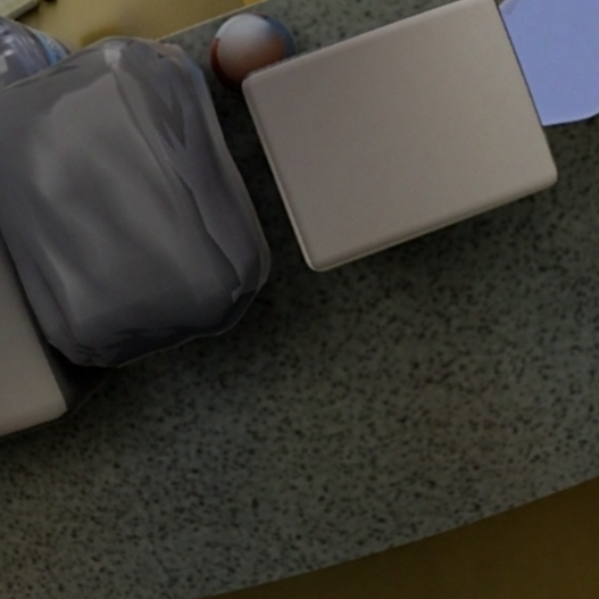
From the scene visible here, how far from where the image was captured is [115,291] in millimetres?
437

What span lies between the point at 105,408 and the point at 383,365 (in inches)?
9.31

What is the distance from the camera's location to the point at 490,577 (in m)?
1.639

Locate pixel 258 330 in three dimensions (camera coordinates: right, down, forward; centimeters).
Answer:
(-3.3, 2.5, 59.2)

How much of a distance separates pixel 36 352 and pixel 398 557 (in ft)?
4.415

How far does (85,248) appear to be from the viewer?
434 mm

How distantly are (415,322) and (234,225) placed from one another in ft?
0.644

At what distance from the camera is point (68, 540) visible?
2.103 feet

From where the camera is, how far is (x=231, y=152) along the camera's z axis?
56.7cm

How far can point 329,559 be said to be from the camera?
62.8 centimetres

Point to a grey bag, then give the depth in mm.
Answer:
[118,250], 435 mm

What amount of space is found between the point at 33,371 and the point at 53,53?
39.41 inches

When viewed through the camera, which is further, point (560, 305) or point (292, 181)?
point (560, 305)

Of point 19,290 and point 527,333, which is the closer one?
point 19,290

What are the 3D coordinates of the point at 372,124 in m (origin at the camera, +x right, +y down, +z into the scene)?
(0.036, -0.087, 0.362)

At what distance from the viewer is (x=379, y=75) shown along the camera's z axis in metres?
0.357

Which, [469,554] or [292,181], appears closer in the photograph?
[292,181]

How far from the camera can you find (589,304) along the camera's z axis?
1.881 feet

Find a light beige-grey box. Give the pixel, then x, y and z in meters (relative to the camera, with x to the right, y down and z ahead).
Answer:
(419,96), at (0.060, -0.102, 0.358)
